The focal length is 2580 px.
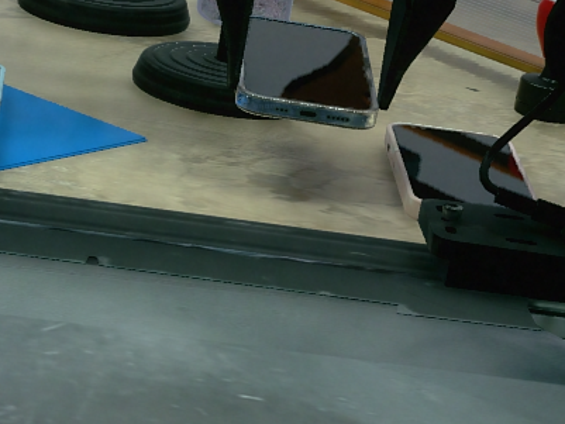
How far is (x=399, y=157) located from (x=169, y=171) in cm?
13.6

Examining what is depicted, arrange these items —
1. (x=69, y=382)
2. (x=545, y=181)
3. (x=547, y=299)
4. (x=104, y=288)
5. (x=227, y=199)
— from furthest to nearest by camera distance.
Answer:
(x=545, y=181)
(x=227, y=199)
(x=547, y=299)
(x=104, y=288)
(x=69, y=382)

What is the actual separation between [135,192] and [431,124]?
0.286 metres

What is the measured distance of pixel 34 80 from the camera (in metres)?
1.529

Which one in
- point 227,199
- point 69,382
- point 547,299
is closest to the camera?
point 69,382

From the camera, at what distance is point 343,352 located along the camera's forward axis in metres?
1.148

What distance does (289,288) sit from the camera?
4.003 feet

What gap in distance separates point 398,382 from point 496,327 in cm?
10.6

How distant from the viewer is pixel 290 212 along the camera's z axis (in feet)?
4.470

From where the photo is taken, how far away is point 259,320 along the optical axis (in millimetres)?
1172

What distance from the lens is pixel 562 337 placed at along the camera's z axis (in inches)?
49.51

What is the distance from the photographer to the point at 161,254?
123.8 cm

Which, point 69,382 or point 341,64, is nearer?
point 69,382

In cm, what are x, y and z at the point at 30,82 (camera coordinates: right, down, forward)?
(-14.9, -7.6, 152.4)

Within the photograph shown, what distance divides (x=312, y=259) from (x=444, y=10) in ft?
0.511

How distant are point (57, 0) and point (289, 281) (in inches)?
19.30

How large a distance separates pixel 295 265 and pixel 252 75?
0.165 metres

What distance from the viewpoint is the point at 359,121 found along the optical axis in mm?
1356

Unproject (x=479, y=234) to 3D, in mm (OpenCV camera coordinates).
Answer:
(97, 11, 1268)

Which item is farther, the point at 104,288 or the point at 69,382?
the point at 104,288

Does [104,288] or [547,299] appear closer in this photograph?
[104,288]

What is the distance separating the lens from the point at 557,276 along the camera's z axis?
126.1 cm

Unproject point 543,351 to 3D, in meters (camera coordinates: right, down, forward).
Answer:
(0.121, 0.065, 1.192)
